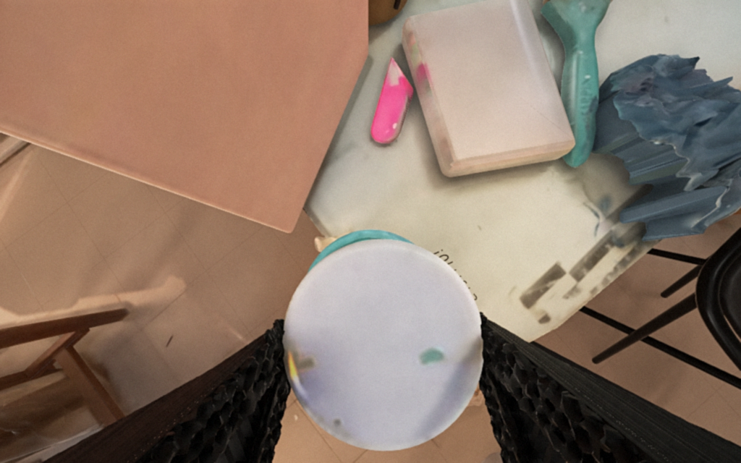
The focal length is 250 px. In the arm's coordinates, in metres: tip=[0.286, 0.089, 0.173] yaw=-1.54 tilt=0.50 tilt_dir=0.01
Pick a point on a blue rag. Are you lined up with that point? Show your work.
Blue rag: pixel (666, 107)
Where the gripper would land: (380, 299)
Error right in the picture ≈ 0.185 m
Error up in the picture ≈ 0.115 m
Picture right, in the arm's axes = (cos(yaw), sin(yaw)) = (cos(-1.54), sin(-1.54)) = (0.031, -1.000)
Picture up, in the arm's axes = (-sin(yaw), cos(yaw)) = (1.000, 0.031)
Move = error right × picture right + error up × picture up = 0.185 × (0.031, -1.000) + 0.115 × (1.000, 0.031) = (0.121, -0.181) m
Target = tip + move = (0.286, 0.089) + (0.121, -0.181) = (0.407, -0.092) m
Distance to move = √(0.121² + (-0.181)²) = 0.218 m
Lined up (within 0.02 m)? 0.218 ≥ 0.02, so no
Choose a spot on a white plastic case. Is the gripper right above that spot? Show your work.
White plastic case: pixel (480, 121)
Where the gripper would land: (380, 299)
Error right in the picture ≈ 0.074 m
Error up in the picture ≈ 0.119 m
Picture right, in the arm's axes = (cos(yaw), sin(yaw)) = (cos(-1.54), sin(-1.54)) = (0.031, -1.000)
Picture up, in the arm's axes = (-sin(yaw), cos(yaw)) = (1.000, 0.031)
Move = error right × picture right + error up × picture up = 0.074 × (0.031, -1.000) + 0.119 × (1.000, 0.031) = (0.121, -0.070) m
Target = tip + move = (0.286, 0.089) + (0.121, -0.070) = (0.407, 0.019) m
Distance to move = √(0.121² + (-0.070)²) = 0.140 m
Lined up (within 0.02 m)? 0.140 ≥ 0.02, so no
